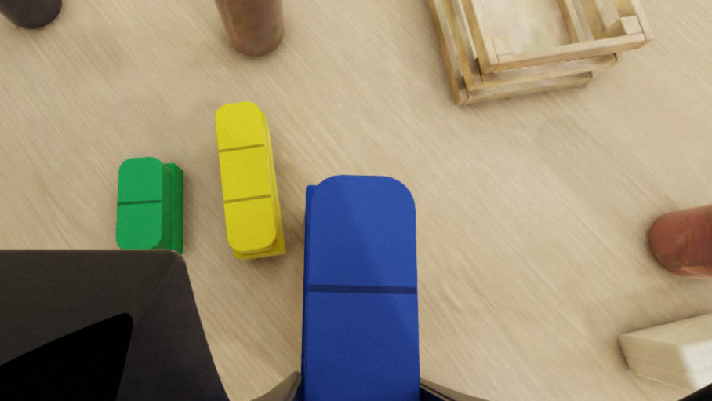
> How far are you from the yellow building block located at (256, 205)? Measure from the fingertips. Measure in centimeters. Digits only.
12.3
> how far forward along the gripper's axis is the green building block located at (159, 193) relative to the finger tips
Measure in centimeters. Digits only.
13.6
> For alignment with the green building block located at (159, 193), how should the TCP move sideways and vertically in the tool frame, in centimeters? Digits only. Positive means right and down.
(-10.8, -0.6)
